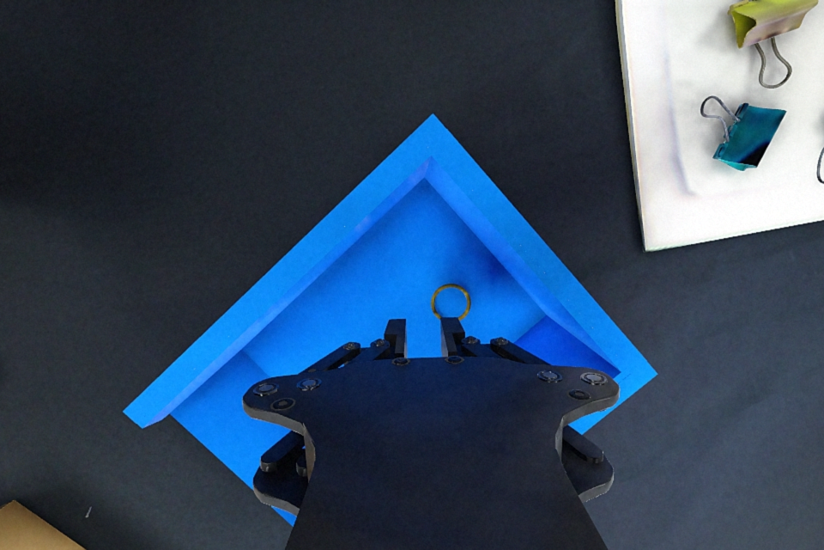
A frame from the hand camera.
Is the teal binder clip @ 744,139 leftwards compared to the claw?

nope

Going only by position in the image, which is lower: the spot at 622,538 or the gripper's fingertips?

the spot at 622,538

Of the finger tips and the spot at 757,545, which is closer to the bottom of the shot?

the spot at 757,545

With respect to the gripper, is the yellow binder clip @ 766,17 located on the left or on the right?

right

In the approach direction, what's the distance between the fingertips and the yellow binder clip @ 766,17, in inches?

1

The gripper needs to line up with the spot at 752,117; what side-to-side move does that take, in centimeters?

15 to the right

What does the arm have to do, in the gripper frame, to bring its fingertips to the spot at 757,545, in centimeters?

20 to the right / 14 down / 4 forward

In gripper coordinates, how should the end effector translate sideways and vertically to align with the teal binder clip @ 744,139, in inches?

6 to the right / 3 up

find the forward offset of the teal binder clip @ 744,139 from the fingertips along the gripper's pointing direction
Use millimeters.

31

